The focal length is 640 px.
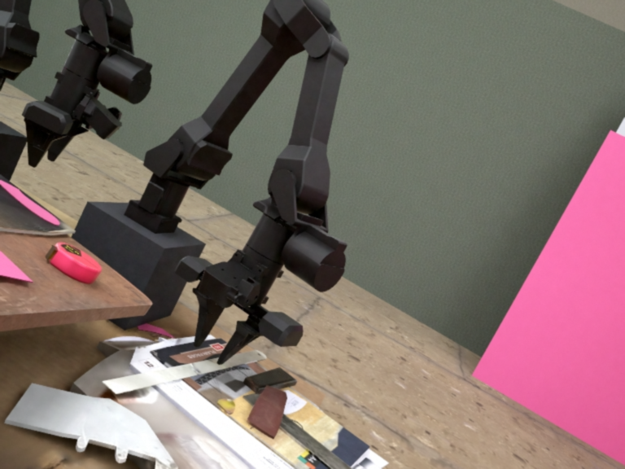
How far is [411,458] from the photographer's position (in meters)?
1.072

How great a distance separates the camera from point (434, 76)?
2.112 metres

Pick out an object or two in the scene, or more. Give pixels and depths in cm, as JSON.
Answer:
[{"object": "pink scrap", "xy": [43, 214], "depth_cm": 81.6}, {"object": "white printed paper sheet", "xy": [260, 453], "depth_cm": 72.9}, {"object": "silver metal ruler", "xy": [142, 378], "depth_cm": 75.1}, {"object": "red-brown sanding block", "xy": [263, 419], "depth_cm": 78.9}]

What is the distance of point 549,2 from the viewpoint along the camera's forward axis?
2.015 meters

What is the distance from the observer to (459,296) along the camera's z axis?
2.114 metres

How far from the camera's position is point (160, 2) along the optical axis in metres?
2.358

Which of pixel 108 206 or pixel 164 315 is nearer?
pixel 108 206

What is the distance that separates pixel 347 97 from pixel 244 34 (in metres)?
0.444

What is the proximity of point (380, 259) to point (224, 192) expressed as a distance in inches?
24.17

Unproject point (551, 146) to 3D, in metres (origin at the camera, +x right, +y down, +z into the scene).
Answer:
(0.755, -0.279, 2.026)

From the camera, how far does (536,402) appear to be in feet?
5.801

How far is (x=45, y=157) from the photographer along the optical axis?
1.739 meters

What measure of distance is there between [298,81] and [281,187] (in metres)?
1.508

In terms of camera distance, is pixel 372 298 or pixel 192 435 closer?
pixel 192 435

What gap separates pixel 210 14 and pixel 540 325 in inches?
60.64

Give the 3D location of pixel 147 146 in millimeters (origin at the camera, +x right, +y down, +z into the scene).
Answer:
(-614, -326, 2389)

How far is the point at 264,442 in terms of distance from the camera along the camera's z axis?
753 millimetres
